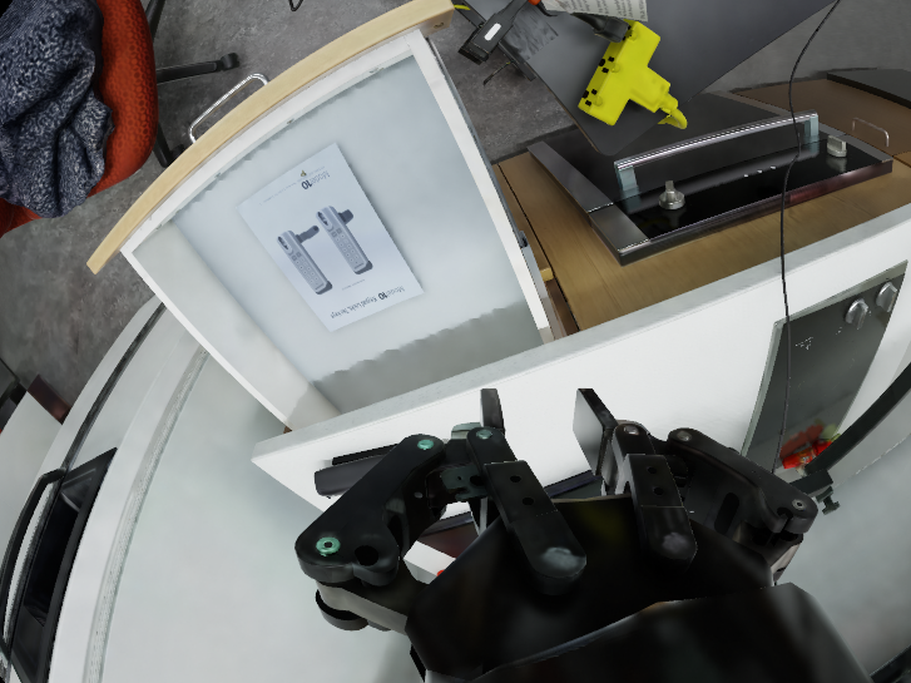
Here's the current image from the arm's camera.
**Question:** How far must I push the gripper forward so the fingertips line up with the paper booklet seen at column 332, row 216? Give it in cm. Digits only.
**Answer:** 29.3

**Question:** Fingertips: closer than 60 cm to the drawer seen at column 410, row 149?
**Answer:** Yes

**Question:** How much more forward travel do the fingers need to be level with the yellow power splitter seen at column 609, row 89? Give it in cm. Digits only.
**Answer:** 19.6

**Question:** Lateral offset, tool tip to the paper booklet seen at column 332, row 216? Give it in cm. Digits only. Positive means left.
**Answer:** 18.4

**Question:** Under 16 cm from my fingertips to the spot at pixel column 729, row 268?
**Answer:** No

**Question:** Give me the in-plane correction for aiming the gripper at the yellow power splitter seen at column 609, row 89. Give it in cm. Digits only. Positive means left and down.
**Answer:** [-10.3, -21.6]

**Question:** the move, not forward, that aims the claw at the spot at pixel column 372, row 278? Give it in cm. Digits only. Positive means left and down.
**Answer:** [14.7, -1.6]

**Question:** Up or down relative to the camera picture to get the arm pointing at the paper booklet seen at column 332, row 216?
**Answer:** up

